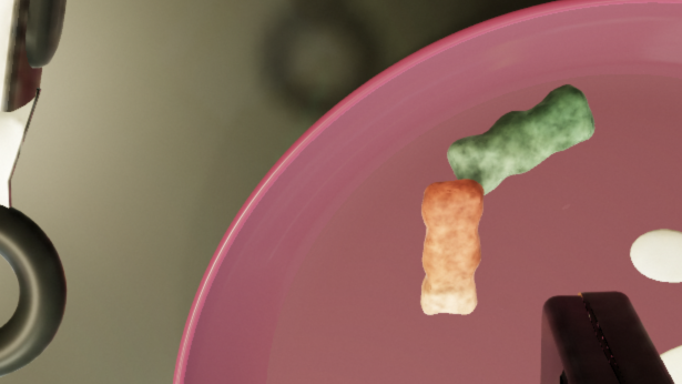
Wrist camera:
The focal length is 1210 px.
Input: The gripper must shift which way to line up with the pumpkin seed at (x=677, y=262), left or right?
Output: Right.
Input: The gripper must shift which way to line up with the orange sweet at (x=448, y=238), left or right?
Output: Left.
Input: The gripper must shift which way to line up with the point at (x=38, y=219), left or right?
Output: Left.
Input: How far off are the gripper fingertips from the green sweet at (x=536, y=132)? No need to be exact.
Output: Around 8 centimeters.
Input: How far past the fingertips, in the pointing direction, is the point at (x=38, y=219)? No need to be exact.
Output: Around 9 centimeters.
Input: Guess how far the orange sweet at (x=448, y=238) is from the lens. No need to be exact.
Output: Around 24 centimeters.
